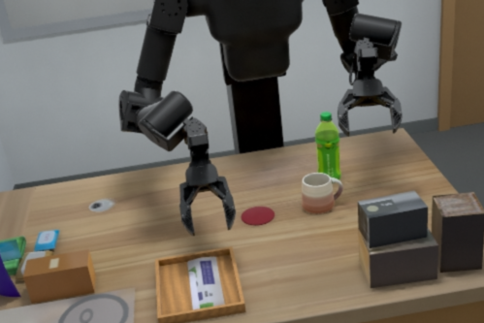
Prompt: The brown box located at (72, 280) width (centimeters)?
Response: 10 centimetres

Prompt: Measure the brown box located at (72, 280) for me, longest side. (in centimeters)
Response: 16 centimetres

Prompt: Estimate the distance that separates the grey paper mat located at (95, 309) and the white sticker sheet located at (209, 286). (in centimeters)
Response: 26 centimetres

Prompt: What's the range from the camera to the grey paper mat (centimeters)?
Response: 155 centimetres

